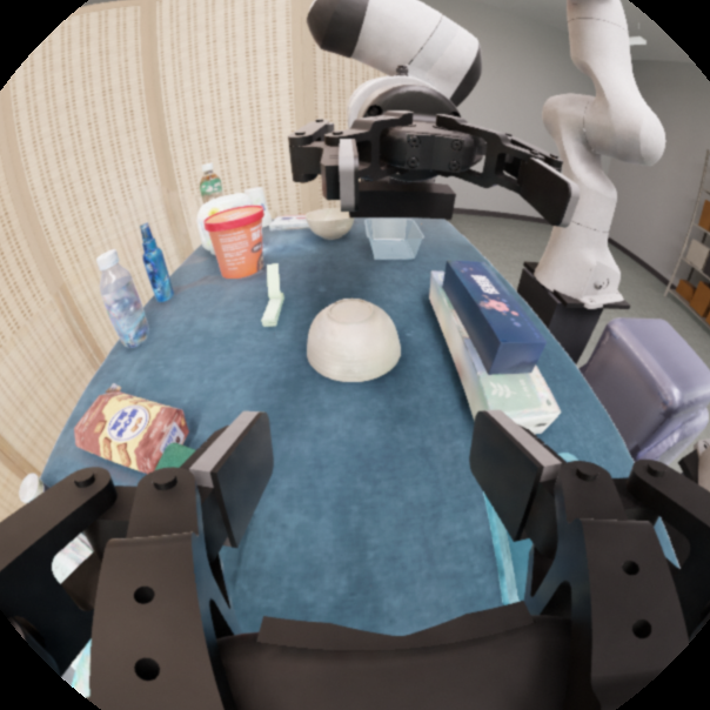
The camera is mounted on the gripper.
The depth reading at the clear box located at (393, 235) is 0.65 m.
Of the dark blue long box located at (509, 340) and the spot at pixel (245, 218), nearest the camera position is the dark blue long box located at (509, 340).
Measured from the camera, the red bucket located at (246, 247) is 0.50 m away.
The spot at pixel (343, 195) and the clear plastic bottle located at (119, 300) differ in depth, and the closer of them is the spot at pixel (343, 195).
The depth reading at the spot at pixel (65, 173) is 0.50 m.
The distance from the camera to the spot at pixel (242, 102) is 0.68 m.
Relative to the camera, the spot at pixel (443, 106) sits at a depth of 0.15 m.
